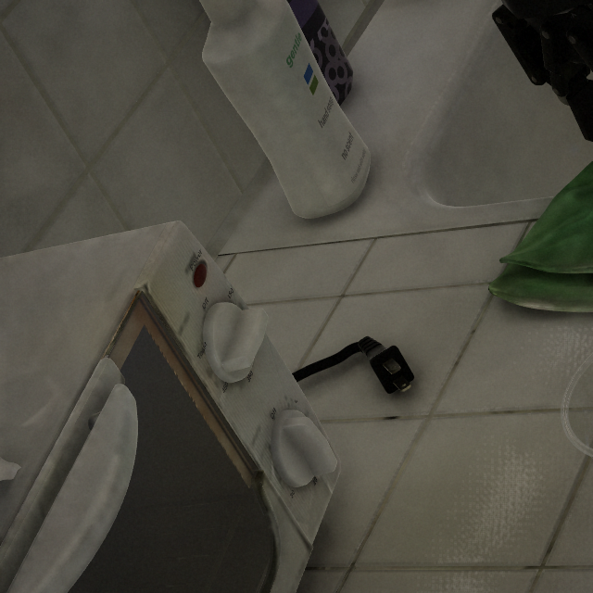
please estimate depth for the white soap bottle at <261, 92>
In feet, please. 4.4 feet
please estimate depth for the spot at pixel <5, 264>
In feet, please. 3.5 feet
please estimate depth for the spot at pixel <345, 69>
In feet, please. 4.9 feet
